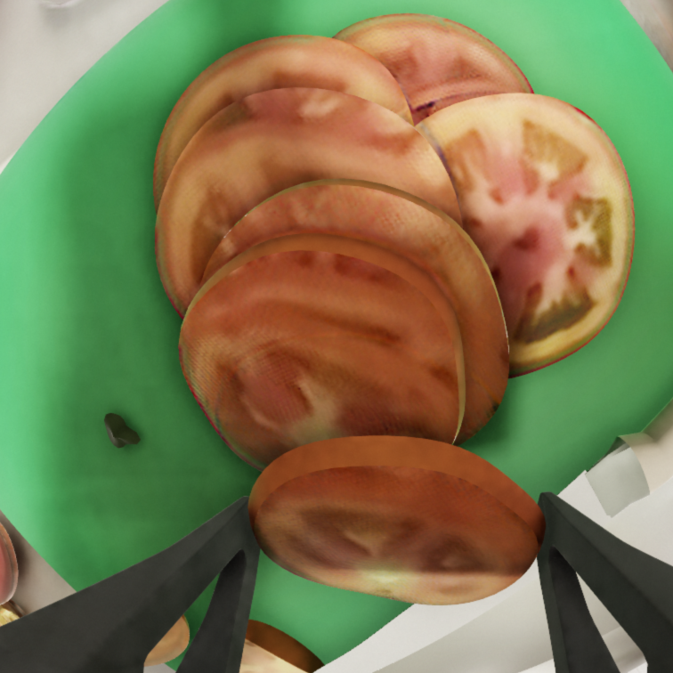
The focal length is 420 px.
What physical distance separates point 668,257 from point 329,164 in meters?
0.118

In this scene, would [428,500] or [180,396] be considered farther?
[180,396]

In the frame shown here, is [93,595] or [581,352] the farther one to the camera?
[581,352]

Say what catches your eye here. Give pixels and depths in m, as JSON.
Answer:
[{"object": "kitchen knife", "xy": [629, 466], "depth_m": 0.106}, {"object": "tomato slice", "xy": [378, 514], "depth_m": 0.086}]

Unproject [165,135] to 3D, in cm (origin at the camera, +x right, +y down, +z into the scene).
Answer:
(-4.8, -5.5, 10.0)

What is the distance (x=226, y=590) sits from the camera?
0.090 metres

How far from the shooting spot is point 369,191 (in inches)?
3.18

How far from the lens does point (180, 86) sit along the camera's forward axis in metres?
0.108

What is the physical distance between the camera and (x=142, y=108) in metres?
0.109

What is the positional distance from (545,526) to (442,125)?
0.329 feet

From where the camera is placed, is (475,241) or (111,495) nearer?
(475,241)

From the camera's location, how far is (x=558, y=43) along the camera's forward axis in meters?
0.101

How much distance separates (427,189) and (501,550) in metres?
0.086

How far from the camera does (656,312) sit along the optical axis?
0.374 feet

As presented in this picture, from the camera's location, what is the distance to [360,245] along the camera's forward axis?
0.278 feet

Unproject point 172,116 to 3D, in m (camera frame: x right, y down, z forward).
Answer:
(-0.045, -0.060, 0.098)

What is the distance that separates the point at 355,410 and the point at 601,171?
0.296ft

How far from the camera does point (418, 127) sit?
8.7 centimetres
